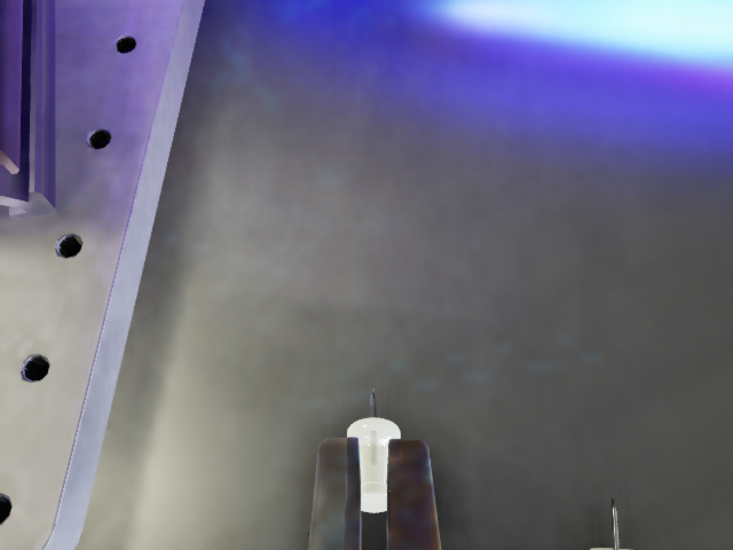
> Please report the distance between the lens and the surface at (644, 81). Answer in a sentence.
In camera coordinates, the surface at (644, 81) has a depth of 17.2 cm.
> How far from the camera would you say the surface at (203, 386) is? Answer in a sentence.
Relative to the camera, the surface at (203, 386) sits at a depth of 14.6 cm.
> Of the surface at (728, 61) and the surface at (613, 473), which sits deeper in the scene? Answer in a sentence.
Between the surface at (613, 473) and the surface at (728, 61), the one that lies farther from the camera is the surface at (728, 61).
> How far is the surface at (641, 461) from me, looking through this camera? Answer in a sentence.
The surface at (641, 461) is at a depth of 13.9 cm.
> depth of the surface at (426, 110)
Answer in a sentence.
The distance between the lens and the surface at (426, 110) is 17.0 cm.
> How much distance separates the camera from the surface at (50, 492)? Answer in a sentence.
Along the camera's viewing axis, the surface at (50, 492) is 12.6 cm out.
